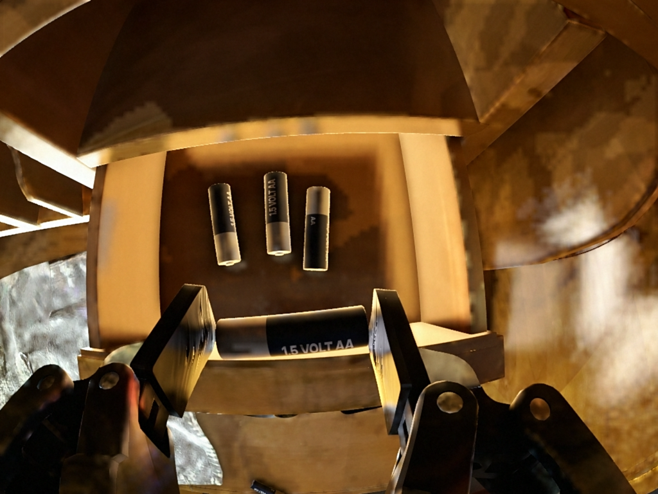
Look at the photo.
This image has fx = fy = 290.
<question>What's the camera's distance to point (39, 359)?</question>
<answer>29.7 cm</answer>
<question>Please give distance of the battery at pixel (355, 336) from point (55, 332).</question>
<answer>50.1 cm</answer>
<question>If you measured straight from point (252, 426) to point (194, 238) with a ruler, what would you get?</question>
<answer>26.8 cm</answer>
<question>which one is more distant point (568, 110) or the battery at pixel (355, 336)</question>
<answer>point (568, 110)</answer>
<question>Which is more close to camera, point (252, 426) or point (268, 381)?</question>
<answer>point (268, 381)</answer>
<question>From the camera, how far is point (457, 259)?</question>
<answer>12.8 cm</answer>
